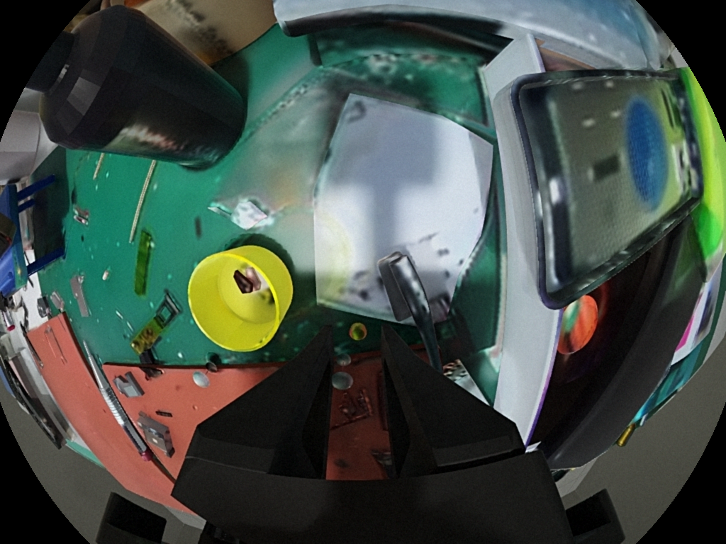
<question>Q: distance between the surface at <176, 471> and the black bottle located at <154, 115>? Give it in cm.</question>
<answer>~27.8 cm</answer>
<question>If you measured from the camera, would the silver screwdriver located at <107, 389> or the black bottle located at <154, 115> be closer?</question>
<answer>the black bottle</answer>
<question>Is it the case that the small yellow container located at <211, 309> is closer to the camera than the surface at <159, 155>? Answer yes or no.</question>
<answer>no</answer>
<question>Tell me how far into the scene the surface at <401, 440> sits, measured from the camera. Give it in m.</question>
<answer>~0.082 m</answer>
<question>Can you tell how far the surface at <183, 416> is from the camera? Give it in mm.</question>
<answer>~133 mm</answer>
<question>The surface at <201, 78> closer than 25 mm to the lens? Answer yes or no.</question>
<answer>no</answer>
